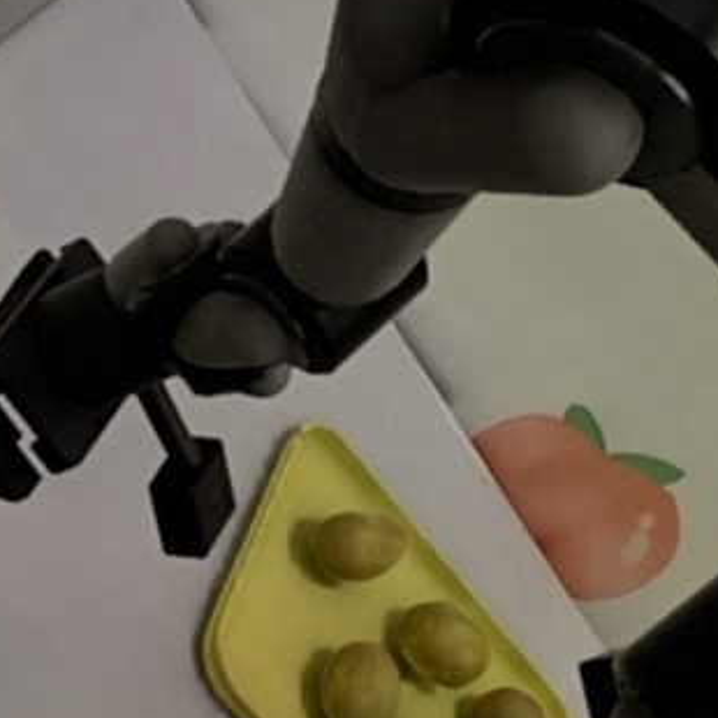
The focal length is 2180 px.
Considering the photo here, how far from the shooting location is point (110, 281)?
2.986ft

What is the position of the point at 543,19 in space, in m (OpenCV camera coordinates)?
(0.044, -0.082, 0.543)

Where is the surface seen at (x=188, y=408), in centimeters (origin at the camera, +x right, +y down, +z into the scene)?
(-9.8, 2.9, 125.8)

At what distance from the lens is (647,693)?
697mm

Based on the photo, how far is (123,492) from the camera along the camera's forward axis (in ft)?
3.899

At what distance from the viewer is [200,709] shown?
117.7cm

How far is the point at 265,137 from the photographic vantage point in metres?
1.414

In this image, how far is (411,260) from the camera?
2.474 feet

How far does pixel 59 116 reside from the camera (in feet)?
4.118

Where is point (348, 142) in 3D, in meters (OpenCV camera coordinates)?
(-0.003, -0.065, 0.661)

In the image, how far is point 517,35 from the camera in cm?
55.3

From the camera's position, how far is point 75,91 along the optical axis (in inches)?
50.20
